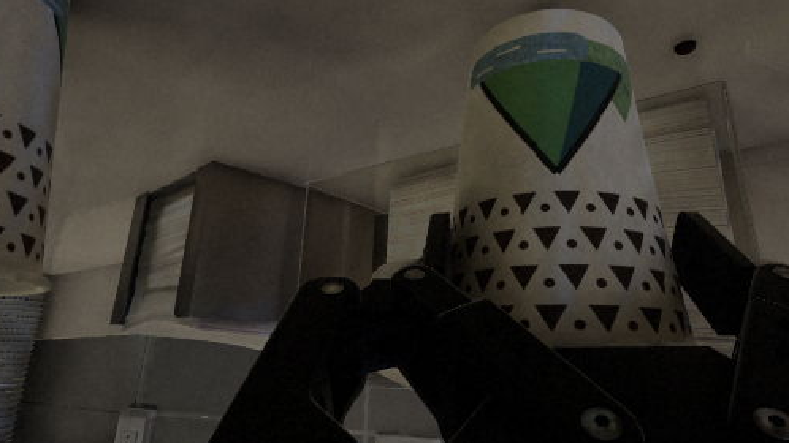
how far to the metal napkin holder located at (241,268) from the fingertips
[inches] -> My estimate: 10.6in.
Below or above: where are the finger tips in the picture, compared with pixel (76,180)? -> The finger tips appear below pixel (76,180) in the picture.
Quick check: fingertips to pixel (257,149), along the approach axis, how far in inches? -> Around 6.6in forward.
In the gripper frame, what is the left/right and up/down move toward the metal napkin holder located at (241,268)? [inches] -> It's 7.6in to the left and 4.2in down.
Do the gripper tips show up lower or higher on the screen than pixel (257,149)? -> The gripper tips are lower in the frame.
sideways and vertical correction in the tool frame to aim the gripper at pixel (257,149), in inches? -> It's 6.9in to the left and 0.9in down.
